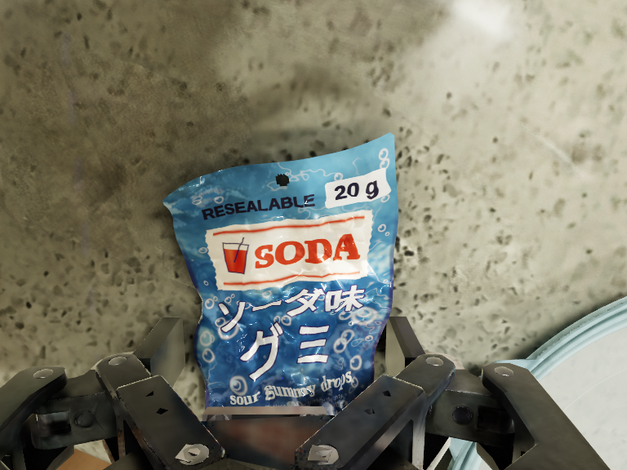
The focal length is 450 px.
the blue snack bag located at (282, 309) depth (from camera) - 166 mm
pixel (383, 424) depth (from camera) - 97 mm
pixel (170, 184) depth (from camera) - 168 mm
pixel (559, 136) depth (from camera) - 167 mm
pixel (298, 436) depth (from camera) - 106 mm
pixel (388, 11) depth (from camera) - 158 mm
